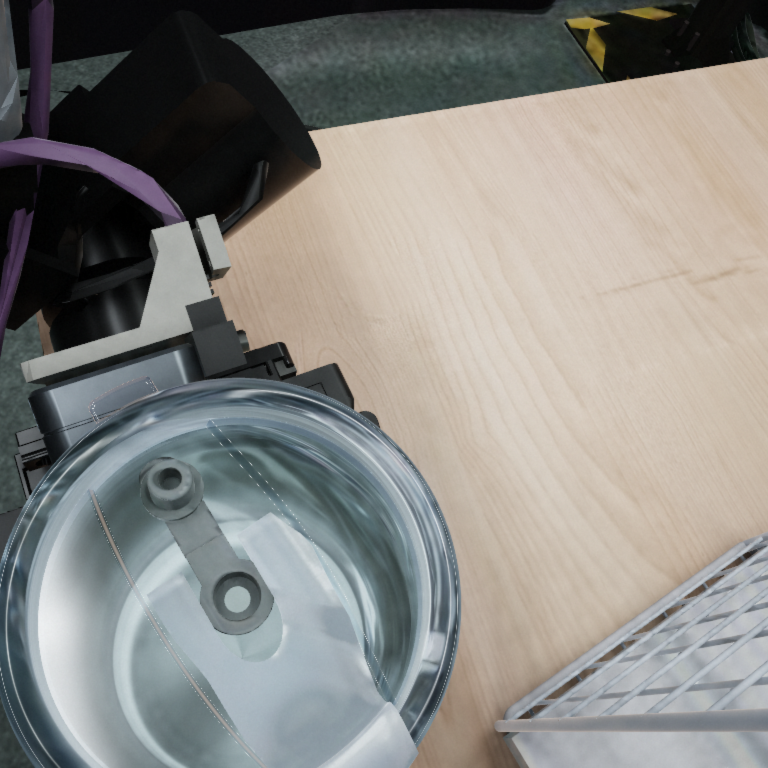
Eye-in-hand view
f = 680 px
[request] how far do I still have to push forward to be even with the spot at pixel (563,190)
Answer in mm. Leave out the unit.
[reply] 354
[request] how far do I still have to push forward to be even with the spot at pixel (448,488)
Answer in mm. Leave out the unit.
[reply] 237
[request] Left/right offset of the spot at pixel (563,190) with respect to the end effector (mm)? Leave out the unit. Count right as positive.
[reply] 133
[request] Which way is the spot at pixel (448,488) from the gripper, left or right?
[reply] right
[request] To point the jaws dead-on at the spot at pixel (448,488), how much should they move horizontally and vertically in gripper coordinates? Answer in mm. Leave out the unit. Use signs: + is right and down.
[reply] [50, 54]
